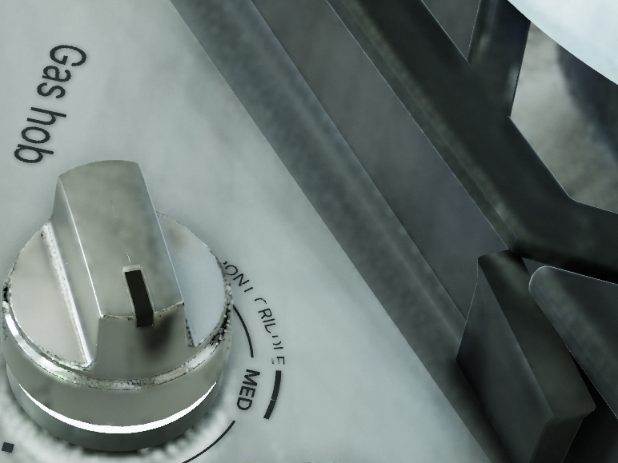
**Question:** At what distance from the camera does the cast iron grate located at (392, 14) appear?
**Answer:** 622 millimeters

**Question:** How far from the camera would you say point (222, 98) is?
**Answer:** 649 millimeters

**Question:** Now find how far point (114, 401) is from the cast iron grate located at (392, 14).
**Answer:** 98 millimeters

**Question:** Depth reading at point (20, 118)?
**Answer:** 641 millimeters

